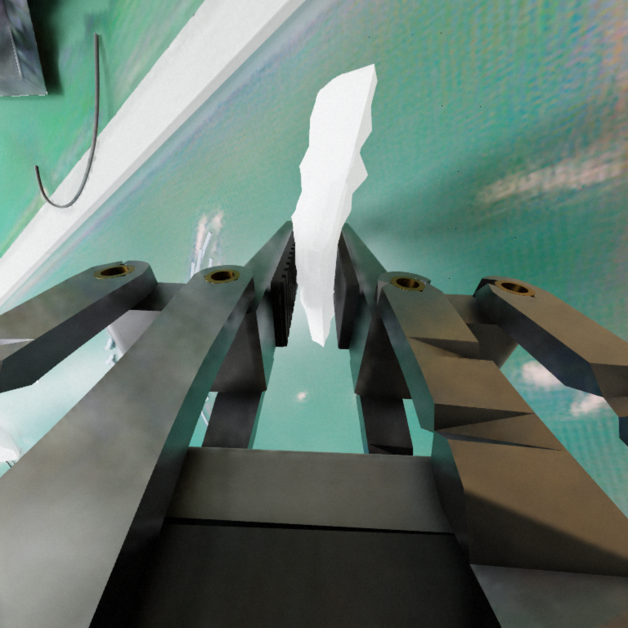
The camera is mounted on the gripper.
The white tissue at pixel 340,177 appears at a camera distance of 5.3 cm.
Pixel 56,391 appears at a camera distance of 37.2 cm.
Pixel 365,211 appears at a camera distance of 14.0 cm.
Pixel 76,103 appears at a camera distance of 19.0 cm.
